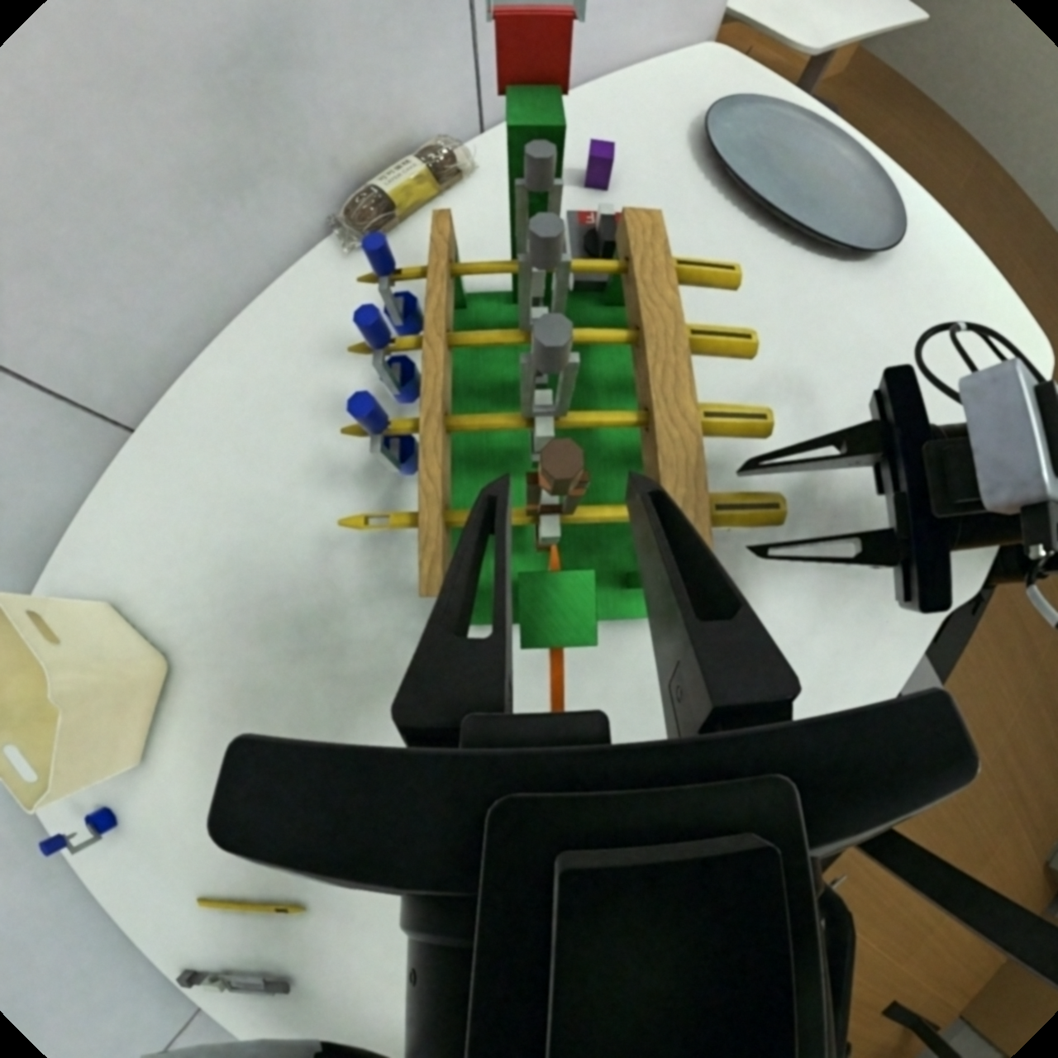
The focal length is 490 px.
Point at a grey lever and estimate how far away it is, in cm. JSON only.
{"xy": [545, 345], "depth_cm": 13.9}
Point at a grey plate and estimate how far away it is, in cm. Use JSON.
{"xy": [834, 193], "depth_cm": 33.8}
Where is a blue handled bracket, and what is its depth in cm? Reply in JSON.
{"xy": [97, 821], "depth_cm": 24.3}
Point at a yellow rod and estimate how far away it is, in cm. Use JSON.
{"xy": [713, 415], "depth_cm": 21.4}
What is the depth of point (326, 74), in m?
0.20
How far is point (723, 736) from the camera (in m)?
0.05
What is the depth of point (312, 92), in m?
0.21
